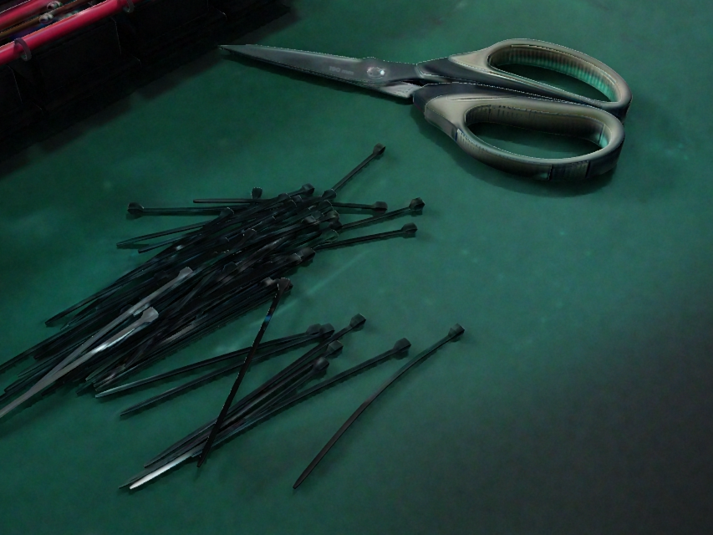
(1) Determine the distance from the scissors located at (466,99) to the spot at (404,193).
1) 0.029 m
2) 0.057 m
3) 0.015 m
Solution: 2) 0.057 m
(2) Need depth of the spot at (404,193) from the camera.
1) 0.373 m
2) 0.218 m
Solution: 1) 0.373 m
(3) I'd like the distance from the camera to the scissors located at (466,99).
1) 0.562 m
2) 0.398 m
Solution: 2) 0.398 m
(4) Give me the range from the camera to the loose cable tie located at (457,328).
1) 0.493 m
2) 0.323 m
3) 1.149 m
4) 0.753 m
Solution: 2) 0.323 m
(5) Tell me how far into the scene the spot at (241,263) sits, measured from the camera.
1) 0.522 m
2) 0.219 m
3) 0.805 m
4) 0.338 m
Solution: 4) 0.338 m
